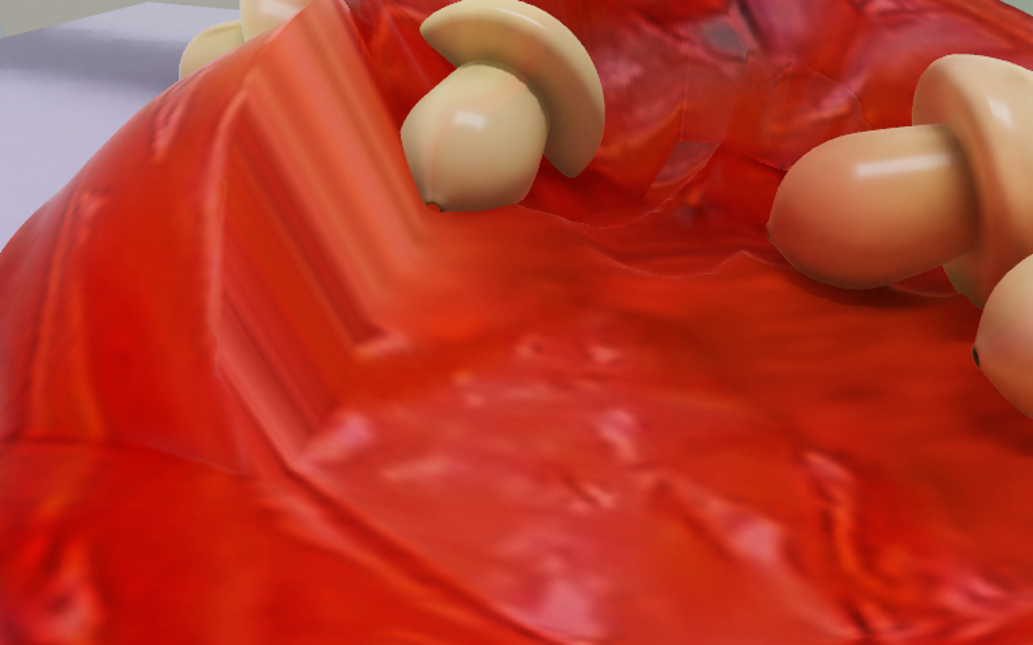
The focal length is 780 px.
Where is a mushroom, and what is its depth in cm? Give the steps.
Location: (495, 45)
Endpoints: (415, 106), (604, 106)
Apparent size = 604 - 415 = 189 px
Physical size ≈ 5.6 cm
Distance from the camera = focal length · physical size / apparent size = 780 · 5.6 / 189 = 23.1 cm
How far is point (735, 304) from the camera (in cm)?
20.4
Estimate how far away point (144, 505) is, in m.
0.106
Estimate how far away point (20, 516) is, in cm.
10.1
